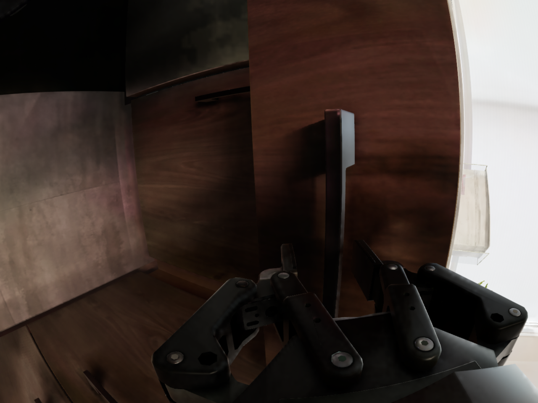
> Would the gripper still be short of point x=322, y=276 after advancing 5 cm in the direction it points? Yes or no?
No
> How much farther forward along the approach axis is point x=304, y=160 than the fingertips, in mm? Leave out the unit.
42
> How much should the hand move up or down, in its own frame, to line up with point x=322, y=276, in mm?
down by 35
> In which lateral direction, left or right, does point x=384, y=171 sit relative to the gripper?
right
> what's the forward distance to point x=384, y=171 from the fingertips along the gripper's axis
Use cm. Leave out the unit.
1.4
